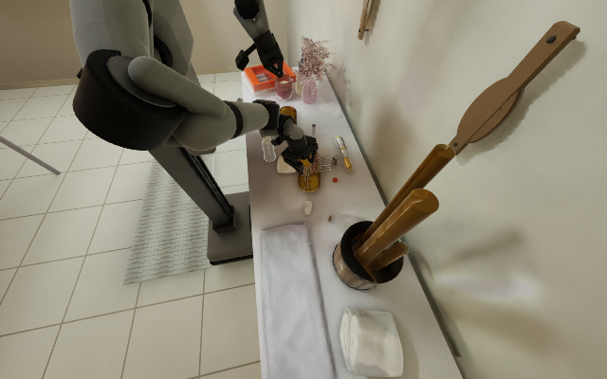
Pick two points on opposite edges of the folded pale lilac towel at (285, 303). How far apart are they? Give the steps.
Real span ≈ 15.5 cm
Endpoints: (263, 306), (320, 300)
Span in pixels = √((320 - 263)² + (306 - 300)²) = 57 px
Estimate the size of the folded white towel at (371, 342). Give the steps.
Real span ≈ 14.1 cm
Endpoints: (340, 342), (401, 342)
Span in pixels = 401 - 340 = 61 px
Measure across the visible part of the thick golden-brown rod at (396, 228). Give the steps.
Real span ≈ 3.6 cm
Endpoints: (387, 218), (403, 235)
Span in pixels = √((403 - 387)² + (235 - 218)²) = 23 px
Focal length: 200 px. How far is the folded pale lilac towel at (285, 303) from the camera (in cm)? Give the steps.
Distance = focal length × real span / span in pixels = 200 × 15.5 / 57 = 54.4 cm
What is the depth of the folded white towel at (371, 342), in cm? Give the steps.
Distance = focal length × real span / span in pixels = 200 × 14.1 / 61 = 46.2 cm
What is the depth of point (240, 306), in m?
1.30
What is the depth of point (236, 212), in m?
1.43
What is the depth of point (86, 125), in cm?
20.5
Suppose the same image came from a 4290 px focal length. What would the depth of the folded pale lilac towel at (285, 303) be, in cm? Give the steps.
Distance = focal length × real span / span in pixels = 4290 × 15.5 / 57 = 1166.6 cm
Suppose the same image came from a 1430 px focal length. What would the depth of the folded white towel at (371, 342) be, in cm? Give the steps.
Distance = focal length × real span / span in pixels = 1430 × 14.1 / 61 = 330.5 cm
